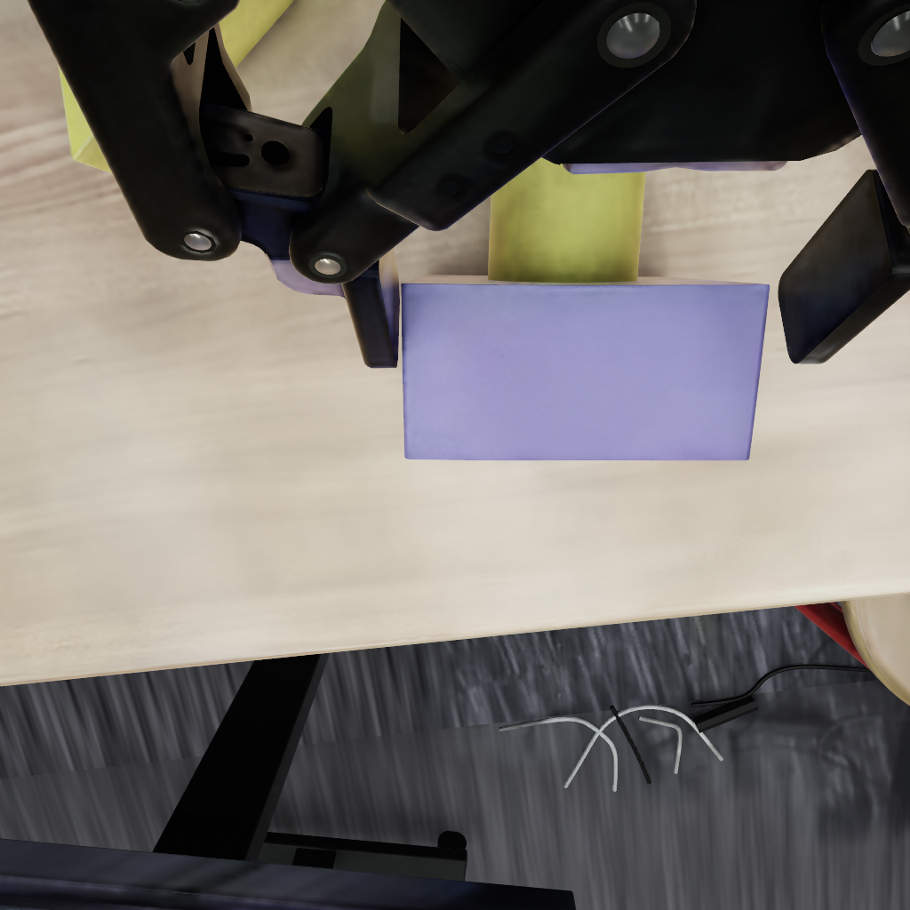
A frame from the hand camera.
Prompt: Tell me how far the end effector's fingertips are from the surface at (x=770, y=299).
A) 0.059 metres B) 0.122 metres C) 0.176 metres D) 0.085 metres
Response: D

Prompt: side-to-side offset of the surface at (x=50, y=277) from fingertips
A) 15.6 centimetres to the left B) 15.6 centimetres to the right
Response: A

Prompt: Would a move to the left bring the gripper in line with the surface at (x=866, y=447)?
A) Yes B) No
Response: B

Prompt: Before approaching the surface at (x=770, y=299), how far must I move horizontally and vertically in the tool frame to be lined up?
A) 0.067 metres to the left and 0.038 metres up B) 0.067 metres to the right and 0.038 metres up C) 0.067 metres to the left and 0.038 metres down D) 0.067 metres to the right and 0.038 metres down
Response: B

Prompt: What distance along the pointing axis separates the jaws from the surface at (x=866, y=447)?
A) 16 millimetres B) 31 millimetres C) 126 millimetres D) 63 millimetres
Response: D

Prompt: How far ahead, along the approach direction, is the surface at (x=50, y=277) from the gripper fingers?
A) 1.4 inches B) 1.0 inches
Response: A

